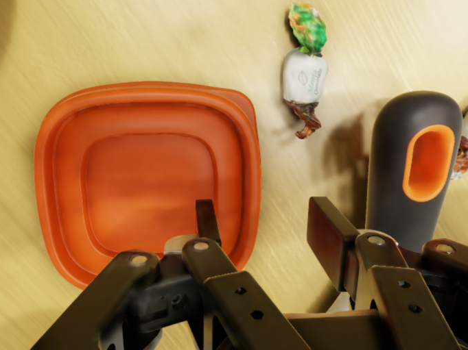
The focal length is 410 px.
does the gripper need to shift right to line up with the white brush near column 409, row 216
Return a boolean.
True

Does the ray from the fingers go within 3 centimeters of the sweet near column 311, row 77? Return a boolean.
False

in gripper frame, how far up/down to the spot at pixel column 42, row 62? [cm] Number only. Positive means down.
-6.2

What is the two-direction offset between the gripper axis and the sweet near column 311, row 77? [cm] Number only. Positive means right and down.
(2.8, -5.6)

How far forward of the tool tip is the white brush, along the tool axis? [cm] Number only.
0.9

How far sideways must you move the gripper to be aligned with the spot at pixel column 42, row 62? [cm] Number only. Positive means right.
-9.7

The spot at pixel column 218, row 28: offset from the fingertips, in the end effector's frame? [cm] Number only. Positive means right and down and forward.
(-1.4, -7.8, 4.4)

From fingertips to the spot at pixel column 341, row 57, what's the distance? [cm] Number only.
9.1

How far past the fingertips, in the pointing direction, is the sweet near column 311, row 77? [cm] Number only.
3.0

